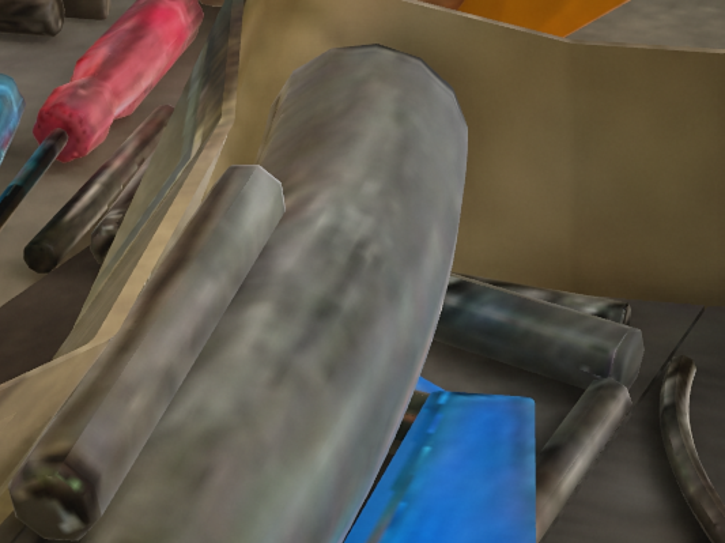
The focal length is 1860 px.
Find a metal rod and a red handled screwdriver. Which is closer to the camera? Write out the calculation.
Metal rod: at (555, 462), depth ~ 35.2 cm
Red handled screwdriver: at (71, 135), depth ~ 55.5 cm
Comparison: 35.2 < 55.5
Closer to the camera: metal rod
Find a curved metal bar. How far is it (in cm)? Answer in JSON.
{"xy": [691, 482], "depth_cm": 35.3}
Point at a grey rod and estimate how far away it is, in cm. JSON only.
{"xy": [129, 393], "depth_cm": 27.4}
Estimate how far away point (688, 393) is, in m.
0.387
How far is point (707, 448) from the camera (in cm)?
37.4
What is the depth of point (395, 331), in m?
0.329
